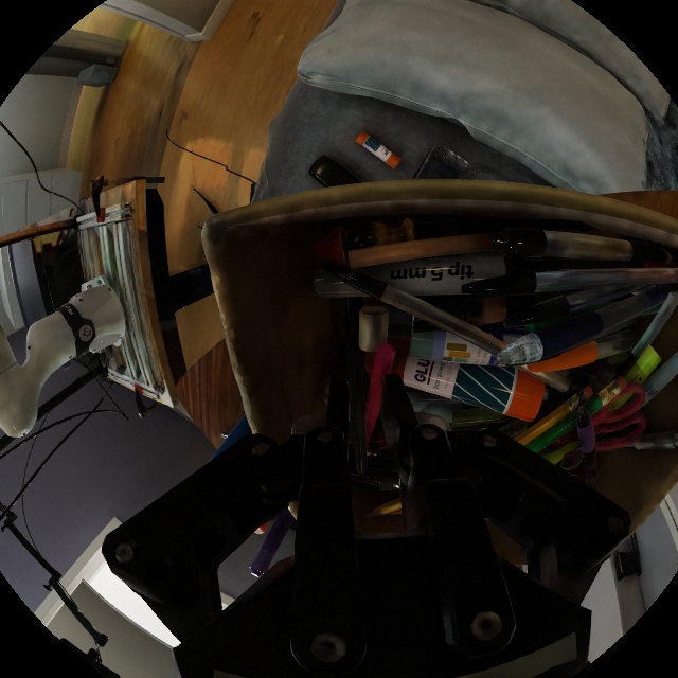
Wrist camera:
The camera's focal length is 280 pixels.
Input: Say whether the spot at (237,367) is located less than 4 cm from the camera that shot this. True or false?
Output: false
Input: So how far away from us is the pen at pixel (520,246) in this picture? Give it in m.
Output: About 0.083 m from the camera.
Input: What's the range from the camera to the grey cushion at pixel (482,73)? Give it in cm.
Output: I'd say 25.8 cm.
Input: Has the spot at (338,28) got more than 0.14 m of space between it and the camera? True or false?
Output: true
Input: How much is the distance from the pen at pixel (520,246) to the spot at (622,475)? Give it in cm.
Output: The distance is about 19.5 cm.
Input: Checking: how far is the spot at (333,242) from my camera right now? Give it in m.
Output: Looks like 0.108 m.
